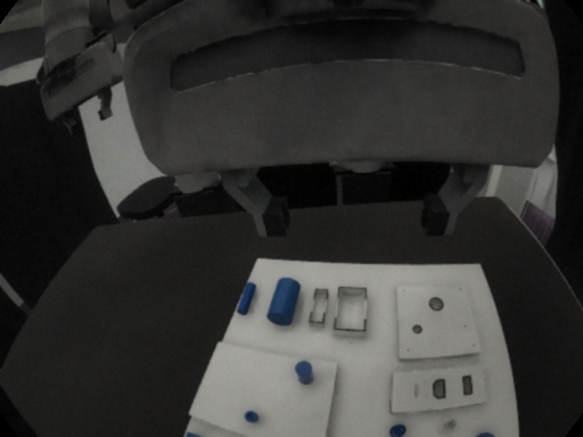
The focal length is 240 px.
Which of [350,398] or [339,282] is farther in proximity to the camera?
[339,282]

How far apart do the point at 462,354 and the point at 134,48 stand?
14.83 inches

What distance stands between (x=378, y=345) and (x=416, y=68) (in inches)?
11.23

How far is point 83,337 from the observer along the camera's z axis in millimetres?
290

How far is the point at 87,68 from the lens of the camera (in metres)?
0.217

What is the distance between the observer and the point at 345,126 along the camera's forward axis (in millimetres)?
81

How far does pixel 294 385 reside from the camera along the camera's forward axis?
0.217 m

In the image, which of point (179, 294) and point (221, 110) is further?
point (179, 294)

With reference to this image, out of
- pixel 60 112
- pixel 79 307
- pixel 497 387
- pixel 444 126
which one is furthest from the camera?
pixel 79 307

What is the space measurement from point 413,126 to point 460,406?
0.927ft

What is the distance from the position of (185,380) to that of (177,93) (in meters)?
0.322

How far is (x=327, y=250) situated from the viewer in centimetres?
40.9

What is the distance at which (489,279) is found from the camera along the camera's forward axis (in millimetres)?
289

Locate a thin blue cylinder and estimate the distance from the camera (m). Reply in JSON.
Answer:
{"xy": [249, 295], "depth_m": 0.330}

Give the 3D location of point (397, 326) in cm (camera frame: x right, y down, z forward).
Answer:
(13.3, 13.5, 26.1)

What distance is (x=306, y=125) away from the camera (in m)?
0.083

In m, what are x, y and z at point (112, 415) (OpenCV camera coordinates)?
(-0.248, 0.273, 0.185)

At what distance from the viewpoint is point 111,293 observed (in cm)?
38.0

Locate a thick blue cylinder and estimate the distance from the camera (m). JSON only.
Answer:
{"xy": [287, 305], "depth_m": 0.288}
